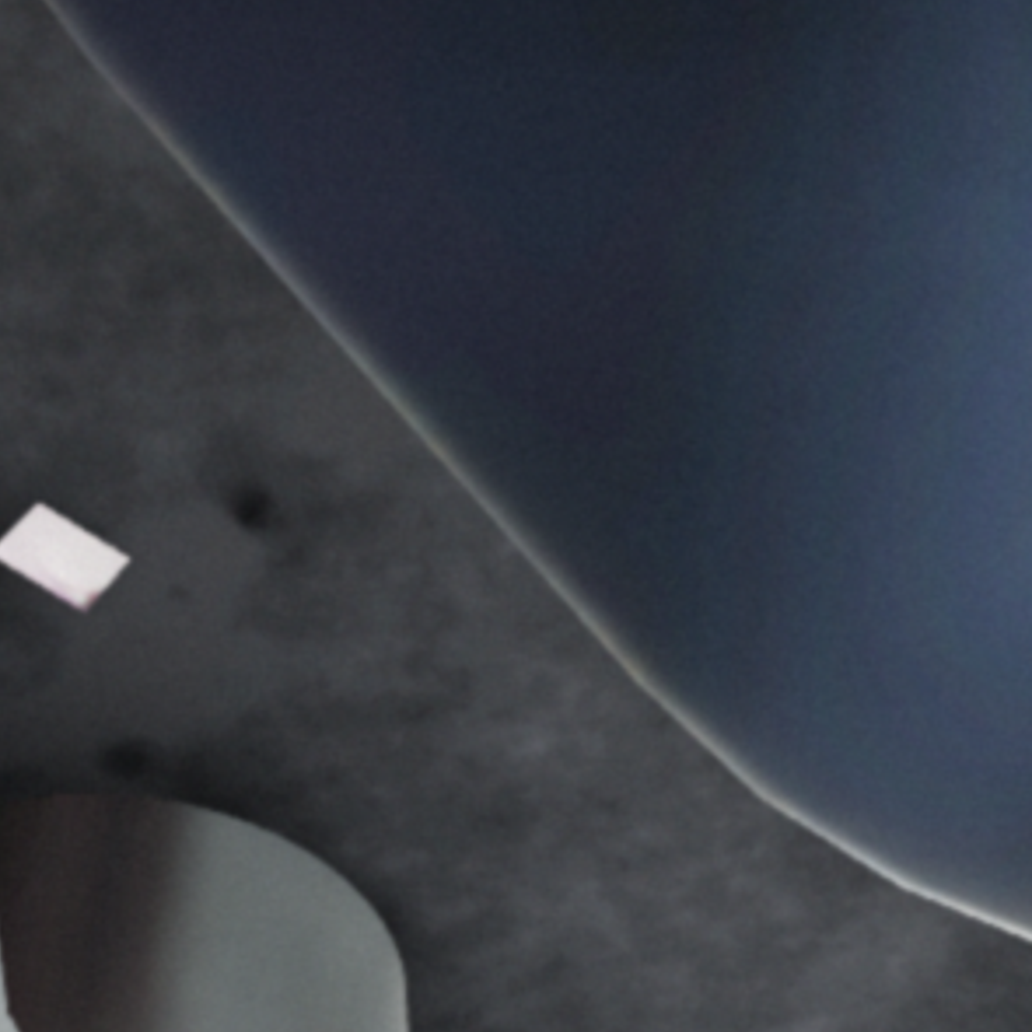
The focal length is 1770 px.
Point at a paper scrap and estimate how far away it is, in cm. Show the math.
Position in the image: (57, 568)
Endpoints: (14, 528), (108, 586)
Apparent span = sqrt((108 - 14)^2 + (586 - 528)^2) = 110 px
True span ≈ 4.5 cm
Distance = focal length * true span / apparent span = 1770 * 4.5 / 110 = 72.4 cm
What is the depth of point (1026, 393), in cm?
20.4
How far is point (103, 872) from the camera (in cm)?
76.0
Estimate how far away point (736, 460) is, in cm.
20.9
